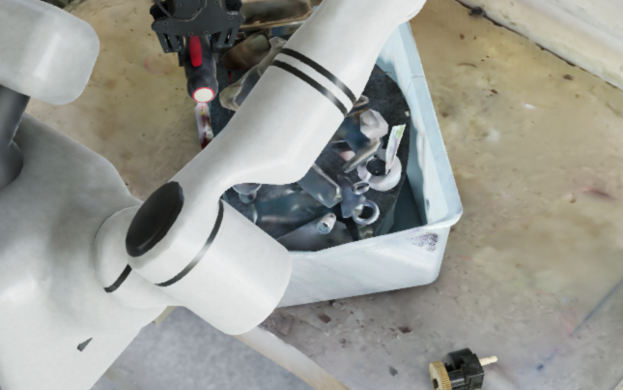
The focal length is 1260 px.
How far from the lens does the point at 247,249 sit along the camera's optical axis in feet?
3.02

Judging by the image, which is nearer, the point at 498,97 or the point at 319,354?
the point at 319,354

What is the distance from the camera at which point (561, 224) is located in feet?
4.74

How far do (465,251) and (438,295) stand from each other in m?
0.07

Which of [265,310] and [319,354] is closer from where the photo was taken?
[265,310]

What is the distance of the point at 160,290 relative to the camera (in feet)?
3.22

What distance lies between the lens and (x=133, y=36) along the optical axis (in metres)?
1.62

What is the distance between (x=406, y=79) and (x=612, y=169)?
26.3cm

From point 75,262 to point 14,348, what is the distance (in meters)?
0.11

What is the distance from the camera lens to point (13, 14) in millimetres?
983

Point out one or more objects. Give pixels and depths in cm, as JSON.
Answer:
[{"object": "metal scrap", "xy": [363, 129], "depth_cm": 135.3}, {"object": "black gearbox", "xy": [462, 380], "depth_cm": 128.7}]

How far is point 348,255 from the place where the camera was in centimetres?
131.5

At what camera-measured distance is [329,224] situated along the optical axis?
4.297ft

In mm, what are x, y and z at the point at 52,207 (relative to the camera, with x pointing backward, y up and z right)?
(-1024, -11, -213)

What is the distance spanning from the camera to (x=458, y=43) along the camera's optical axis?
63.27 inches

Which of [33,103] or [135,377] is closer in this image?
[33,103]

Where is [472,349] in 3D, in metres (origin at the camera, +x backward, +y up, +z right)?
(-1.351, -0.162, 0.169)

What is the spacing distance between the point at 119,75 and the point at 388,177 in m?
0.41
